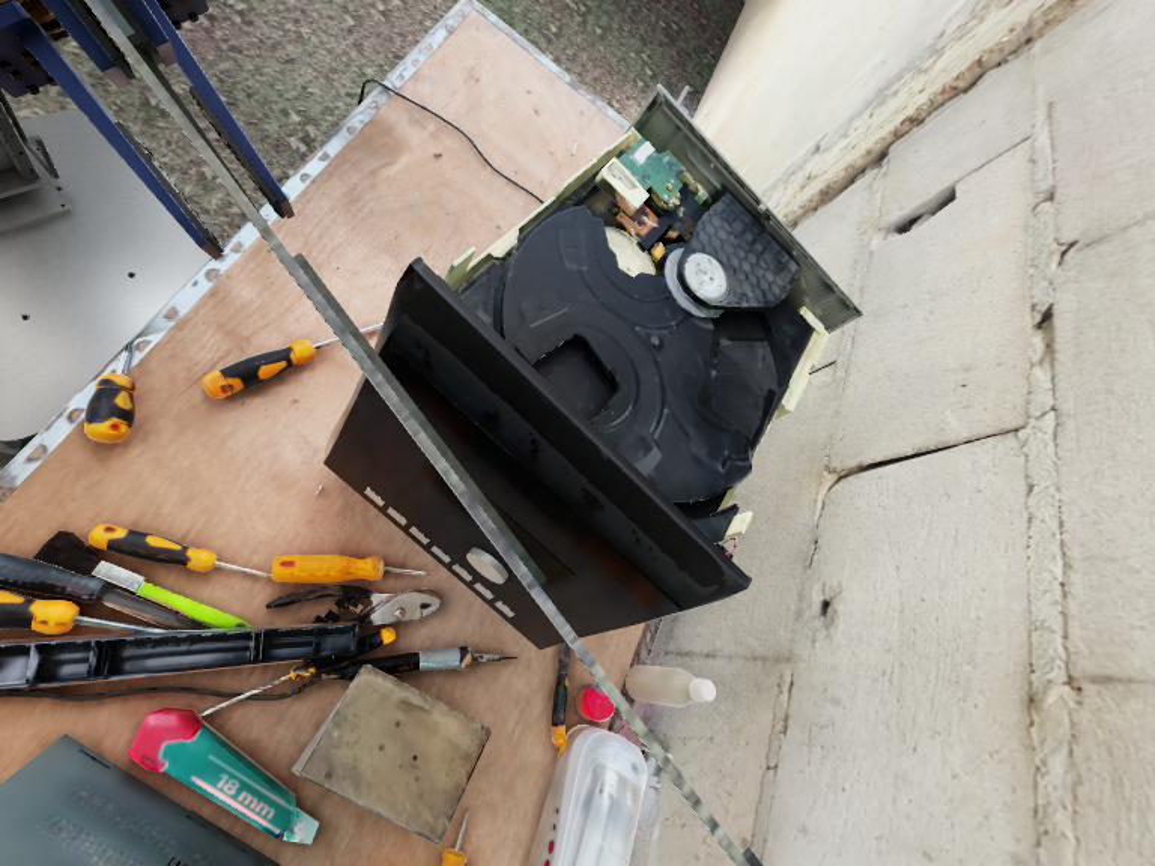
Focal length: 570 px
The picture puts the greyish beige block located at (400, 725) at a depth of 46.2 centimetres.
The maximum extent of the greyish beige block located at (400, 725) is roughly 12.5 centimetres.
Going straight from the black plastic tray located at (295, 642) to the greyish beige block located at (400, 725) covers 11.8 centimetres.
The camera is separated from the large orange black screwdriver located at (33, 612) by 42.0 centimetres.
